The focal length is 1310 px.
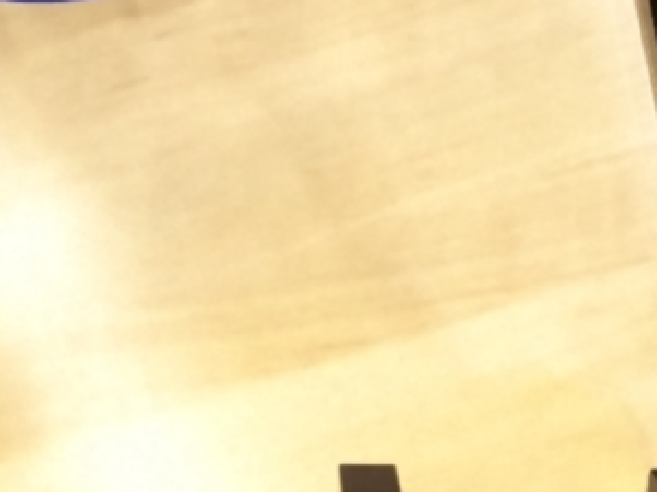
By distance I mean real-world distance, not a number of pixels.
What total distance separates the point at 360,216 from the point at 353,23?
1.57 inches

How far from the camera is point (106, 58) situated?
264mm

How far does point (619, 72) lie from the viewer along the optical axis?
276mm

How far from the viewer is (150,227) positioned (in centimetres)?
27.3

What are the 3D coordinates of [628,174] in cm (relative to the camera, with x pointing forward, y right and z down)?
(28.2, 6.4, -1.5)

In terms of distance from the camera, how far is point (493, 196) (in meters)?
0.28

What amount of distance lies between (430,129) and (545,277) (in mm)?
42

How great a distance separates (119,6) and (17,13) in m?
0.02

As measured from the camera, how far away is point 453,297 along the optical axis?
0.28m

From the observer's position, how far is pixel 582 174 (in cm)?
28.1

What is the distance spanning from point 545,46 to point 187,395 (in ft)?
0.35

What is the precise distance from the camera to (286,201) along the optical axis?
27.5cm

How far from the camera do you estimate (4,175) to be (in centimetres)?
26.7

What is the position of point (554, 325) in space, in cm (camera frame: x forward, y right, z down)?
(28.8, 5.0, 1.8)

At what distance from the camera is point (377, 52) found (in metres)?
0.27

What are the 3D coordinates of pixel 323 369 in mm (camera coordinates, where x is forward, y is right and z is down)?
(285, -1, 27)
